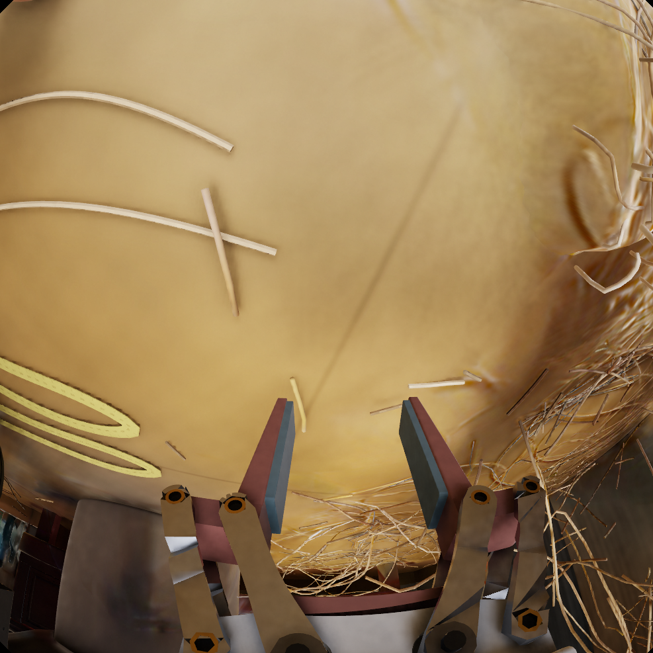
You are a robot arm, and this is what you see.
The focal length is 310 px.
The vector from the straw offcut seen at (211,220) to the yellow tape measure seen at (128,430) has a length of 21.1cm.
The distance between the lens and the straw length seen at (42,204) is 10.3cm.
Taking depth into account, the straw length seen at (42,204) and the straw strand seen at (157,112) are 8.1cm apart.
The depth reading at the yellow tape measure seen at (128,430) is 22.5cm.
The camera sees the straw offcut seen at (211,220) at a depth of 11.9cm.
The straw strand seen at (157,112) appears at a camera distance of 9.1cm.
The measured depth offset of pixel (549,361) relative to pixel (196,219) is 7.7cm.
